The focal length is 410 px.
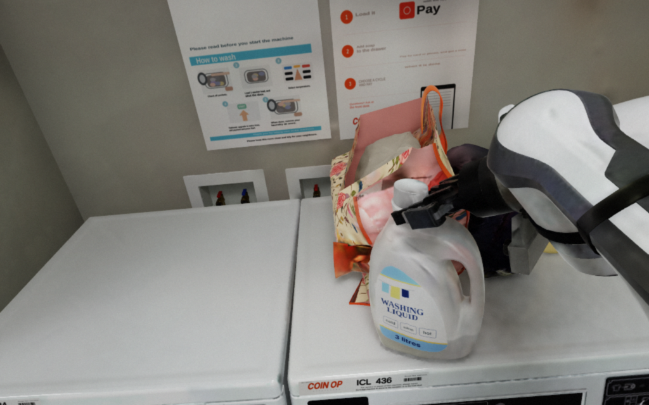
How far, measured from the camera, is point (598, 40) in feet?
3.828

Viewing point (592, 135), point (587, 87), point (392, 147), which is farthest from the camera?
point (587, 87)

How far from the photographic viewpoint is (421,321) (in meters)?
0.658

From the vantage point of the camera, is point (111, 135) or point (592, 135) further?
point (111, 135)

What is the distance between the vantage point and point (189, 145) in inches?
52.40

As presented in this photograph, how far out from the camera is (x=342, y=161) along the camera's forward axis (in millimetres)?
1024

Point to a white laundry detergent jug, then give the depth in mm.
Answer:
(428, 317), 651 mm

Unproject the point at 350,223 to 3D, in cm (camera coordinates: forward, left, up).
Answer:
(78.1, -4.9, -3.9)

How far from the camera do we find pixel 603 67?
3.954ft

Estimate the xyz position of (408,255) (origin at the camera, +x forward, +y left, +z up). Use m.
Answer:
(0.617, -0.127, -0.080)

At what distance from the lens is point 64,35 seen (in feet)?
3.806

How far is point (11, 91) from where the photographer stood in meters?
1.196

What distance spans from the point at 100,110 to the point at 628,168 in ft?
4.508

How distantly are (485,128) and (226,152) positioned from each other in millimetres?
838

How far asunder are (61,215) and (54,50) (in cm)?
52.4

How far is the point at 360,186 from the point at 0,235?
1.012 meters

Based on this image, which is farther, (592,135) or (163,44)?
(163,44)

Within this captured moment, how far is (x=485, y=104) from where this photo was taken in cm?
126.1
